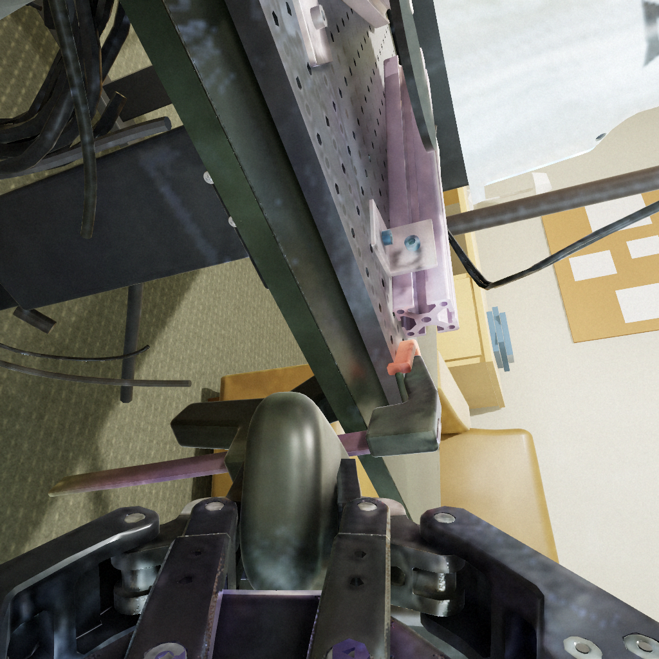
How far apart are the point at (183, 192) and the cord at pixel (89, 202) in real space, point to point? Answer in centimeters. 6.2 centimeters
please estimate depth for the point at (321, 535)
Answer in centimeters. 12.8 centimeters
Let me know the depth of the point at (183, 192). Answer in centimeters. 27.8 centimeters
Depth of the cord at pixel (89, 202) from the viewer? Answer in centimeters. 22.6 centimeters
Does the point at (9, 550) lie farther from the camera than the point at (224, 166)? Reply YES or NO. YES
